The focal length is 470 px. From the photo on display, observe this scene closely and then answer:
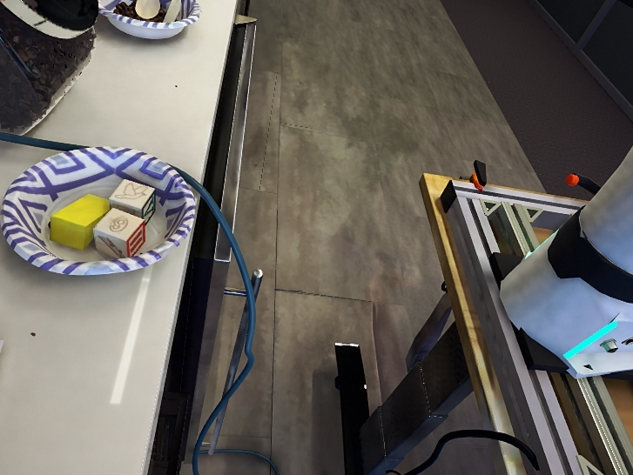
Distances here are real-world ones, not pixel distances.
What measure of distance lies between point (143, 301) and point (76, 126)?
24.4 cm

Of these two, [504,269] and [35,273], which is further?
[504,269]

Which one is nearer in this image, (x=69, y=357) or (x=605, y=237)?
(x=69, y=357)

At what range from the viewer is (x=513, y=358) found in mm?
548

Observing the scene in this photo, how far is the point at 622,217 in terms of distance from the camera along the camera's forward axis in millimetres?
455

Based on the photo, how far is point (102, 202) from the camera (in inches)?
17.36

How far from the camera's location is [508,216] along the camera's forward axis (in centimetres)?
72.7

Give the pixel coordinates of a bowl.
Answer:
(175, 205)

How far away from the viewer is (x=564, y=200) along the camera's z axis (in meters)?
0.800

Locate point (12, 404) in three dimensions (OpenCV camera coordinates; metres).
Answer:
(-0.205, 0.113, 0.315)

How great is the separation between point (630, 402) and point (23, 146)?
0.770m

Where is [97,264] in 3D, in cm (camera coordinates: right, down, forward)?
(-16.9, 2.0, 36.2)

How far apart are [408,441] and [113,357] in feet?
2.068

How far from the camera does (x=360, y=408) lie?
44.94 inches

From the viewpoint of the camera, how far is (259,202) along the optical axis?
1759 mm

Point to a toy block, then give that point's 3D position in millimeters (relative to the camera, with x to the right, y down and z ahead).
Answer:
[124, 232], at (-161, -4, 394)

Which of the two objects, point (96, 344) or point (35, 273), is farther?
point (35, 273)

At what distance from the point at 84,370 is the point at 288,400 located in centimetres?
99.8

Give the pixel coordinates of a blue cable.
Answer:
(201, 191)

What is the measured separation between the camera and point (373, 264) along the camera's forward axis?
168.9 cm
